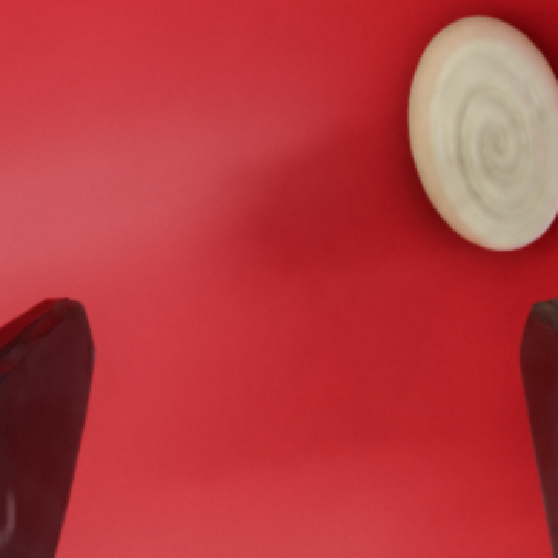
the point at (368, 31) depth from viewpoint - 0.180 metres
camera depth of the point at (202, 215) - 0.191 metres
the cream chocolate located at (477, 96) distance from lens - 0.168 metres
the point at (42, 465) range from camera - 0.131 metres
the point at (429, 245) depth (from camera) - 0.188 metres
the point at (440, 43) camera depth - 0.174 metres
